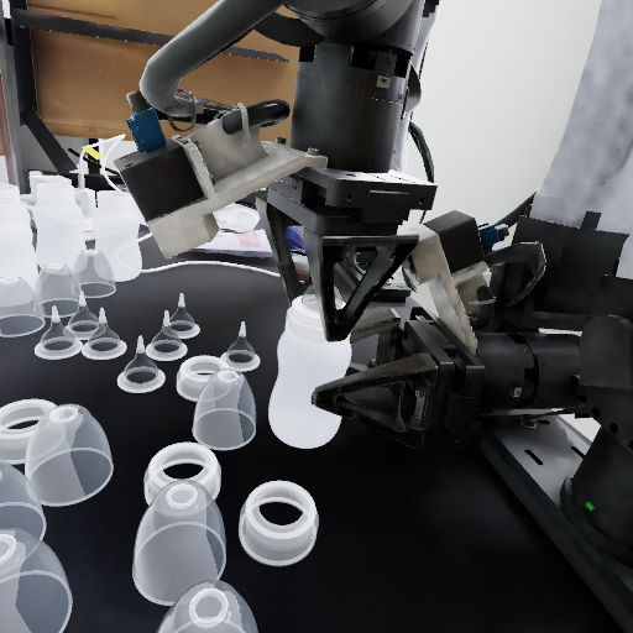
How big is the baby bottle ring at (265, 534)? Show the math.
Real size ≈ 4.3 cm
Edge pixels: (238, 523), (318, 523)
Size in pixels = 318 - 238 = 80 px
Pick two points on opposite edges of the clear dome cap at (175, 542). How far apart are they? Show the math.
Real size ≈ 4.2 cm
Edge pixels: (135, 542), (226, 542)
Size in pixels = 226 - 135 = 91 px
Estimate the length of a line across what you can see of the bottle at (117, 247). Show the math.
Real size ≈ 10.7 cm
Edge pixels: (114, 190), (119, 281)
Size in pixels = √((119 - 114)² + (281 - 190)²) = 91 px
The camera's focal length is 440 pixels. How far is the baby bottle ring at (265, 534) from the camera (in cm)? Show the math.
Depth = focal length × real size / size in pixels = 440 × 4.3 / 80 = 23.6 cm
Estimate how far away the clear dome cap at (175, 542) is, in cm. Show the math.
Depth = focal length × real size / size in pixels = 440 × 4.2 / 91 = 20.3 cm
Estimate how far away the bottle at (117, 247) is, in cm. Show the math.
Depth = focal length × real size / size in pixels = 440 × 10.7 / 91 = 51.7 cm
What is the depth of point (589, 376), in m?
0.230
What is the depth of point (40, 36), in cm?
67.5
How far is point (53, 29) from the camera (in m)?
0.665
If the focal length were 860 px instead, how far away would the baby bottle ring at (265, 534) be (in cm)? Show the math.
Depth = focal length × real size / size in pixels = 860 × 4.3 / 80 = 46.2 cm
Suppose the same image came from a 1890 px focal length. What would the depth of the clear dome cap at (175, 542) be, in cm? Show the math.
Depth = focal length × real size / size in pixels = 1890 × 4.2 / 91 = 87.2 cm
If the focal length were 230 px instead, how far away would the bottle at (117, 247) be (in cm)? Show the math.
Depth = focal length × real size / size in pixels = 230 × 10.7 / 91 = 27.0 cm
